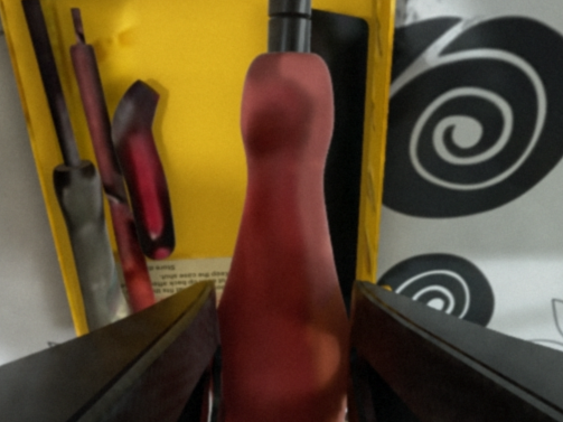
So how far away from us is point (480,174) in this picture in cm? No need to be exact. Just the number.
15
Kindly provide the distance between the red knife seen at (137,102) and the red handled screwdriver seen at (271,274). Measure in cm. No need to be exact. Just the number.
8
whether the red handled screwdriver seen at (271,274) is farther from the viewer than the red knife seen at (137,102)
True or false?
False.
Work out how far point (121,411) is from the camera's viewpoint. Measure in cm. No need to be exact. Just the number.
3
Can you tell if point (459,218) is more than 37 cm away from the camera? True or false?
False.
How far does the camera sit from point (386,104) in cm? No need to be exact. Just the number.
12
Estimate depth: point (452,15). Measure in cm. No need to be exact. Just the number.
13
How far away from the viewer does point (506,7) sit in cm? No need to be exact. Just the number.
13
